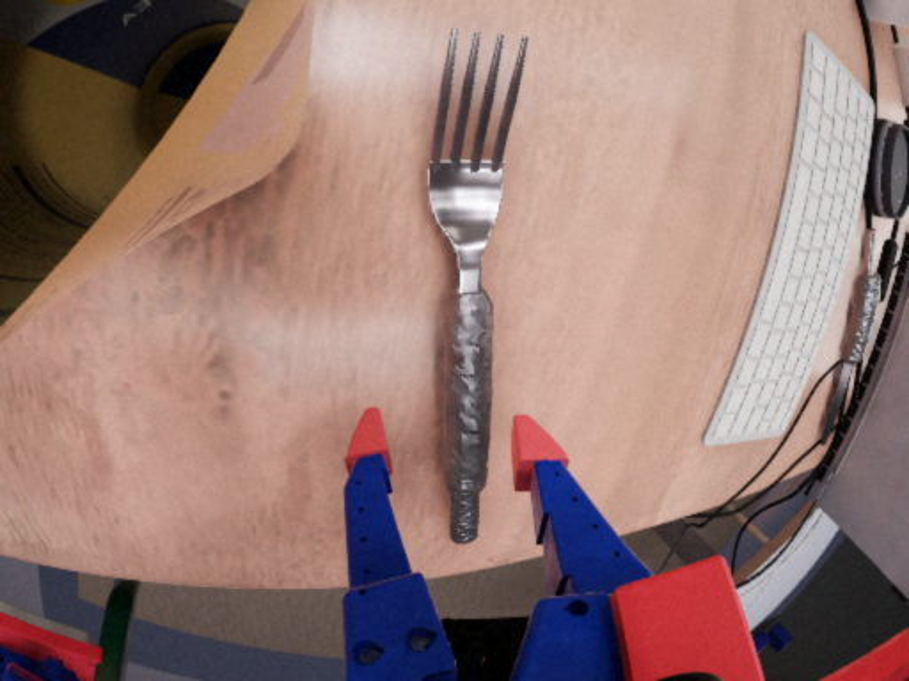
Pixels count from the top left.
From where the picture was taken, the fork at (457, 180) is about 14.2 cm away.
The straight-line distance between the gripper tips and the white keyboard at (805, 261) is 24.5 cm.
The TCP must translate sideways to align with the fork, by 0.5 cm to the left.
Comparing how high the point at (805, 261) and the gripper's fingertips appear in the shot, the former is higher.
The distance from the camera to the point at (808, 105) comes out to 17.8 cm.
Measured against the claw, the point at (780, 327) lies right.
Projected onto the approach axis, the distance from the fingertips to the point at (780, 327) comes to 9.6 cm.
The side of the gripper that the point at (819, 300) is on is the right.
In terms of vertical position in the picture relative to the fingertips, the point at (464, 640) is further down.
